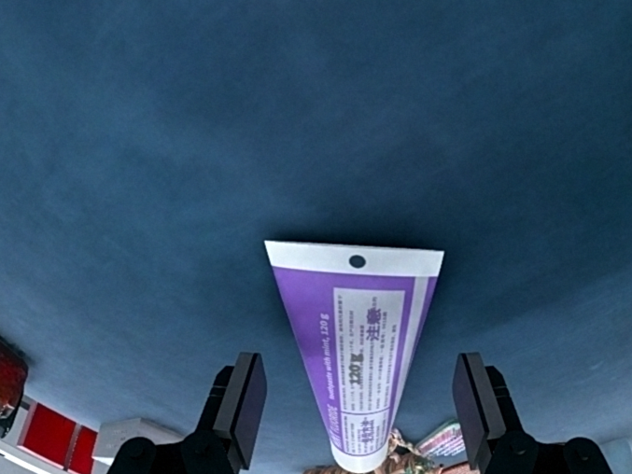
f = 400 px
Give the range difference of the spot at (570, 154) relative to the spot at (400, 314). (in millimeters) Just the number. -32
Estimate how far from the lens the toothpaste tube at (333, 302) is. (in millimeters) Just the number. 123
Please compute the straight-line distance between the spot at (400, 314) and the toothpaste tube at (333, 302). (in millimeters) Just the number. 21
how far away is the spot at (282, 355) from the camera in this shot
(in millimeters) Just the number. 178
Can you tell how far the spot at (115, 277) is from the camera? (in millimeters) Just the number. 147
